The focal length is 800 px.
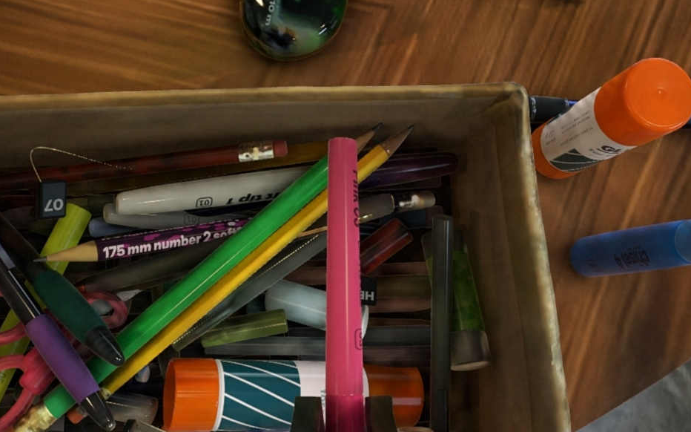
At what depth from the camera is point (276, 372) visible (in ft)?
1.02

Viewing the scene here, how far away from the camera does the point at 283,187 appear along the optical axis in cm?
30.9

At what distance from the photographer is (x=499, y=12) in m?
0.39

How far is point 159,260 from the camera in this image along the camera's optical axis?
0.999ft

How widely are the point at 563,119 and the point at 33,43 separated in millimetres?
240

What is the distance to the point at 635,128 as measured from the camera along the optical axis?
285 mm

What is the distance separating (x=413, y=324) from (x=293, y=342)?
2.21 inches

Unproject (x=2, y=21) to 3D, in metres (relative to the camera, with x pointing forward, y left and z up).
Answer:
(0.363, 0.158, 0.089)

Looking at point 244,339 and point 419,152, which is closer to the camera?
point 244,339

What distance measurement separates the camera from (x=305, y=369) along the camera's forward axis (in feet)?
1.04

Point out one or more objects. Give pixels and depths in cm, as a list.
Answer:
- green pencil (168,311): 29.3 cm
- pink highlighter (345,296): 20.7 cm
- yellow pencil (301,225): 29.8 cm
- orange glue stick (558,139): 34.4 cm
- patterned pencil (121,243): 29.7 cm

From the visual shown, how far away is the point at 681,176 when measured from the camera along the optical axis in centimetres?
38.9

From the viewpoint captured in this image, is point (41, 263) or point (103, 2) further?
point (103, 2)

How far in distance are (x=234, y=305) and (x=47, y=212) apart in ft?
0.25

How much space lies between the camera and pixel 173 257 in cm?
30.5

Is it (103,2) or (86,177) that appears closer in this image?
(86,177)

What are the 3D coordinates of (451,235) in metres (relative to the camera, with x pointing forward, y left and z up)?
(0.307, -0.041, -0.007)

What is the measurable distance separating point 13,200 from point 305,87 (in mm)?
152
